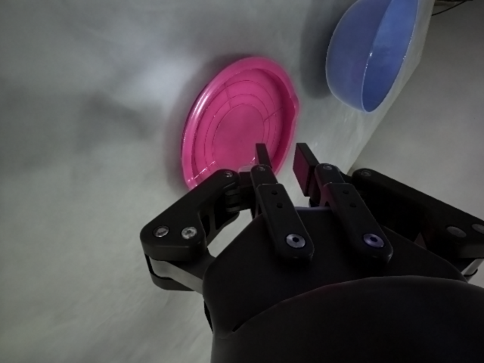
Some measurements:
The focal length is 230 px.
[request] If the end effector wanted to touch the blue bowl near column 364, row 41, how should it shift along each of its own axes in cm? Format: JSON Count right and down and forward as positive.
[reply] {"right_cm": 10.9, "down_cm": -7.1, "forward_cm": 14.2}
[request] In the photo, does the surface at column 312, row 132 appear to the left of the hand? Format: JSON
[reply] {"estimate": false}
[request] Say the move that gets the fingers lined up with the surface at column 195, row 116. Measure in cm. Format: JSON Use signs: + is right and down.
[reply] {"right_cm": -6.7, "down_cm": -1.7}
